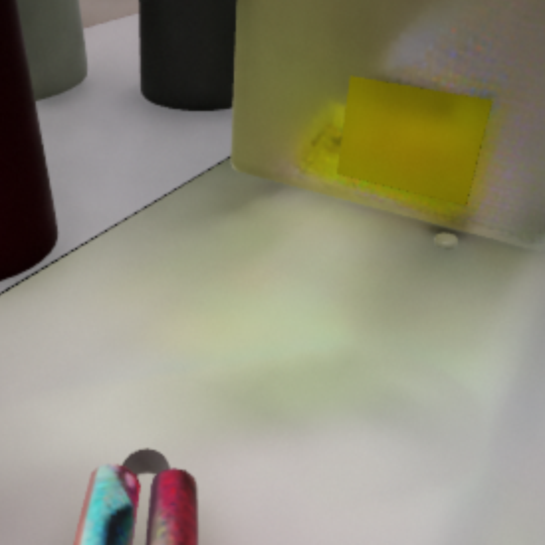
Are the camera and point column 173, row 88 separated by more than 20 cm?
Yes
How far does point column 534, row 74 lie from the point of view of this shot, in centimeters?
20.9 cm
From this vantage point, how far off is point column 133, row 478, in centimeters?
12.6 cm
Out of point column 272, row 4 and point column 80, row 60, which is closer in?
Point column 272, row 4
